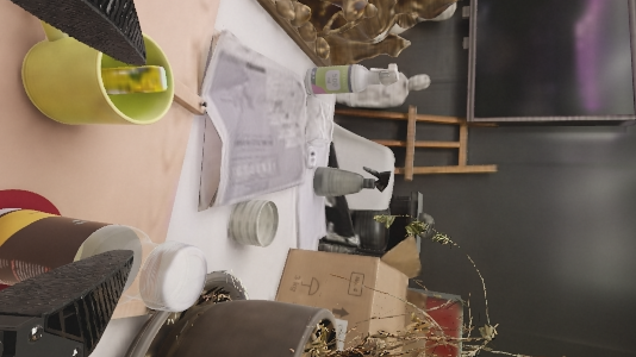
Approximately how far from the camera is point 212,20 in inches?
20.28

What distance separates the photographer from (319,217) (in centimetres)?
102.2

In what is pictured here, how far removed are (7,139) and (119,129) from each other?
107 millimetres

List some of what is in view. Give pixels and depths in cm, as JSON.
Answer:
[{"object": "grey spray bottle", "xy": [340, 180], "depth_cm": 93.3}, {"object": "white green spray bottle", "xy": [323, 85], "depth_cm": 85.8}, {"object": "small round ribbed container", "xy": [251, 221], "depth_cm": 57.3}, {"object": "potted dried plant", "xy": [263, 329], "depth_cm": 40.9}, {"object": "printed papers", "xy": [242, 138], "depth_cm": 58.3}, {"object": "small yellow strip", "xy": [148, 76], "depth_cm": 30.8}]

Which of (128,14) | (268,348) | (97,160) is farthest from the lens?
(268,348)

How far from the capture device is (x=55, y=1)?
0.362 feet

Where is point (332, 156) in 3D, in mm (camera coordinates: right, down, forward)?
(75, -114, 1757)

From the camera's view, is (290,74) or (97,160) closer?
(97,160)

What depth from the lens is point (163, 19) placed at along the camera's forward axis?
1.398ft

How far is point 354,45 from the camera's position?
0.951 m

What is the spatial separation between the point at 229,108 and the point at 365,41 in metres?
0.527

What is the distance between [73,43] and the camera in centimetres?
26.7

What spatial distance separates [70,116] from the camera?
11.42 inches

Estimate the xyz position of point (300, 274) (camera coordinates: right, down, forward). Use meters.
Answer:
(-0.040, 0.219, 0.788)

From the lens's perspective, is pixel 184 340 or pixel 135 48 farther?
pixel 184 340

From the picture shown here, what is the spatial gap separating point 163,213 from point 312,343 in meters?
0.258

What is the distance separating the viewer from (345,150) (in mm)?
1941

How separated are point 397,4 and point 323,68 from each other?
221 mm
